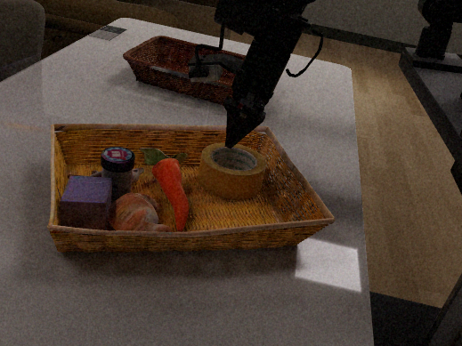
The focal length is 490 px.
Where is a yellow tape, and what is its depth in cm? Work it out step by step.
Pixel: (218, 162)
Edges: (199, 166), (263, 176)
Apparent span = sqrt((263 - 199)^2 + (176 - 166)^2) = 65 px
True span: about 10.8 cm
Distance = focal length * true span / apparent span = 490 * 10.8 / 65 = 81.4 cm
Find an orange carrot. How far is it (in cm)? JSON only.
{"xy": [160, 170], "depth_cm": 78.6}
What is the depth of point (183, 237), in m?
0.63
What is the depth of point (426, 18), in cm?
103.0
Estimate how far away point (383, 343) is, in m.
1.26
